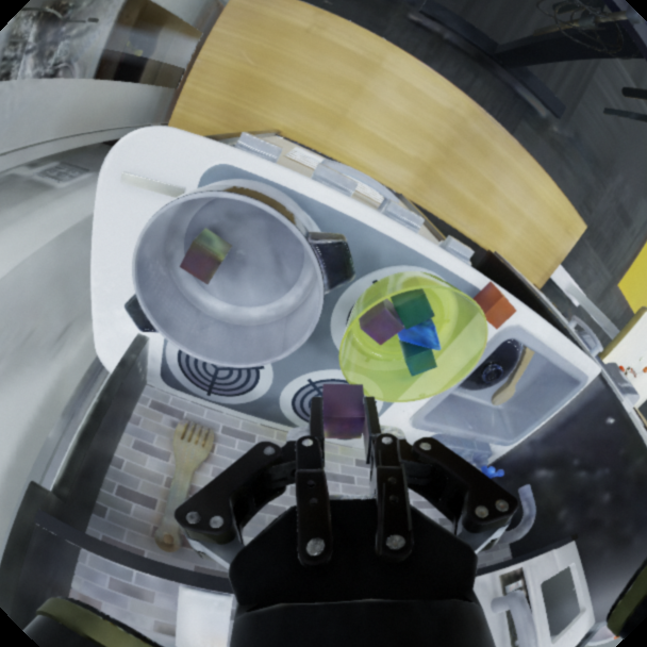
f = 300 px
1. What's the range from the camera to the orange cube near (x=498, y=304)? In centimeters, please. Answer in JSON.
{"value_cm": 21.9}
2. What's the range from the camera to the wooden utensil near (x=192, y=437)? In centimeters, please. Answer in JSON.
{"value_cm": 29.2}
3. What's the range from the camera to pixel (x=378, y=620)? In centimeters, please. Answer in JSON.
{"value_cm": 3.8}
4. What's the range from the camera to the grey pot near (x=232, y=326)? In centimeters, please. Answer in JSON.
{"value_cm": 24.1}
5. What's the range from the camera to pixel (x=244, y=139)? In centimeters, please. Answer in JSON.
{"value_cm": 21.5}
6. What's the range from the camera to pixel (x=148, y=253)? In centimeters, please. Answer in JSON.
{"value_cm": 17.2}
